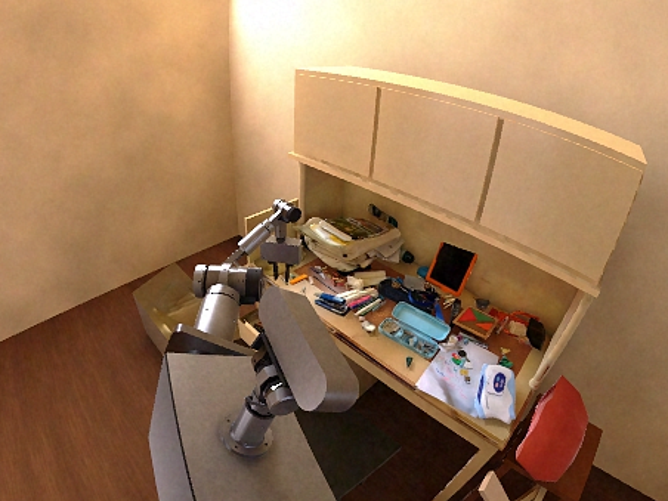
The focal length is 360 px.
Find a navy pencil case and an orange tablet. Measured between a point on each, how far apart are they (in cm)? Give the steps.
Navy pencil case: pixel (386, 287), depth ≈ 137.5 cm
Orange tablet: pixel (454, 259), depth ≈ 141.6 cm
Offset in the image plane ≈ 31.7 cm
Depth offset = 141.6 - 137.5 = 4.1 cm
Total distance = √(offset in the image plane² + depth offset²) = √(31.7² + 4.1²) = 32.0 cm
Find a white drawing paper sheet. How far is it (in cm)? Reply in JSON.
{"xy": [435, 379], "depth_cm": 106.0}
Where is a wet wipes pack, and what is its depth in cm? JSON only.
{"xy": [492, 380], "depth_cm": 96.4}
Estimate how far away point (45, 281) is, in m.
2.023
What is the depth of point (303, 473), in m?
0.387
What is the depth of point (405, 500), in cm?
130.9
